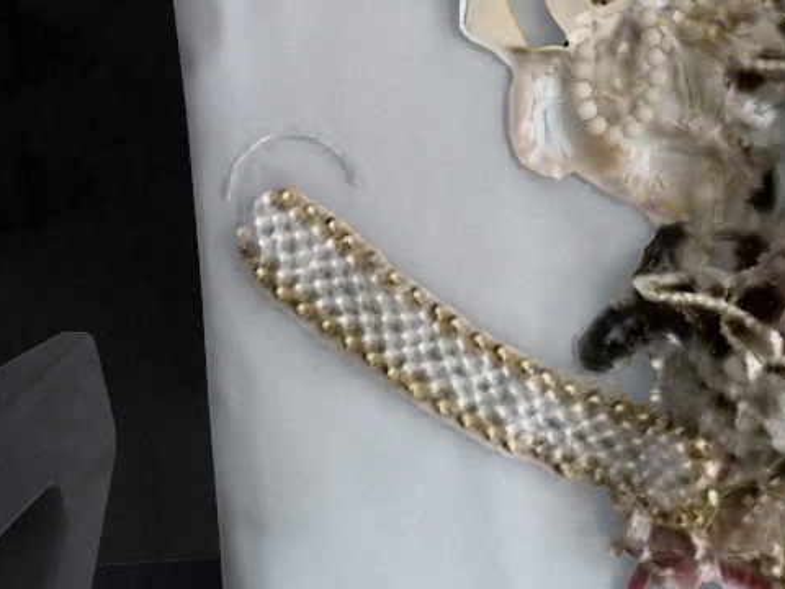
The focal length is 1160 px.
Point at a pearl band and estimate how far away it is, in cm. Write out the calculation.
Pixel: (579, 436)
Edge pixels: (237, 232), (632, 452)
Size in the image = √((632 - 237)² + (452 - 232)²) = 452 px
Actual size ≈ 10.7 cm
Depth = focal length · actual size / size in the image = 1160 · 10.7 / 452 = 27.5 cm
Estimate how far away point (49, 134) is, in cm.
74.9
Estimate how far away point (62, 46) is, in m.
0.742
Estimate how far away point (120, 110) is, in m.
0.747
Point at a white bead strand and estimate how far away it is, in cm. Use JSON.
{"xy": [610, 133], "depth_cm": 26.3}
